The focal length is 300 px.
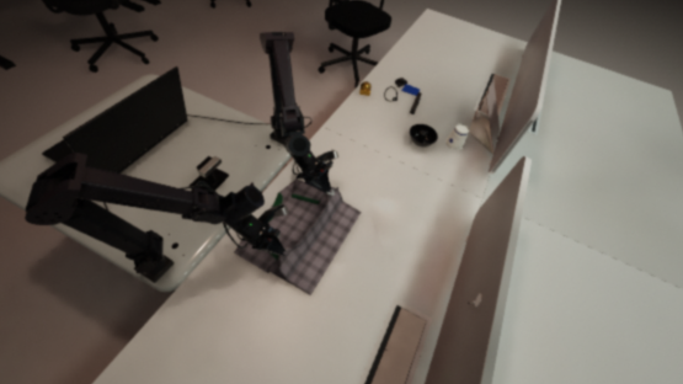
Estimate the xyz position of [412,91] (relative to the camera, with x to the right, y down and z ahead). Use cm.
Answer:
(34.8, -49.1, 146.1)

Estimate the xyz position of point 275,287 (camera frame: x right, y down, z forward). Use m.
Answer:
(-0.189, 0.270, 0.879)

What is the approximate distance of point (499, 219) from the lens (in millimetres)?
760

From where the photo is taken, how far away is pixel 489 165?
1.225 metres

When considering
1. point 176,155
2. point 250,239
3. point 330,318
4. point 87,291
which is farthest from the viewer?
point 87,291

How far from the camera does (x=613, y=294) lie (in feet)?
3.099

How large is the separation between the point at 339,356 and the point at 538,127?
4.351 ft

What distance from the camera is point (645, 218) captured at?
1133 mm

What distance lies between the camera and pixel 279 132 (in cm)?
114.2

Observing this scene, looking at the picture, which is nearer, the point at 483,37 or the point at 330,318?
the point at 330,318

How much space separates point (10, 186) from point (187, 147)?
1.690ft

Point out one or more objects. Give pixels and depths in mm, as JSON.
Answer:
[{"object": "black bowl", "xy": [414, 133], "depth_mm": 1285}, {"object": "folded panel", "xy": [478, 129], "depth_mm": 1343}]

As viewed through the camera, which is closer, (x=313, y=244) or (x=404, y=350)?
(x=404, y=350)

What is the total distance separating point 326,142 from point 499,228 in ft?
2.377

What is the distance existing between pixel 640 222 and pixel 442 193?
773 millimetres

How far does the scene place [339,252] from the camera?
954mm

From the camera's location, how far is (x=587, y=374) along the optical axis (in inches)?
31.80

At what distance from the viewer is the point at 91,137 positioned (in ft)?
2.833
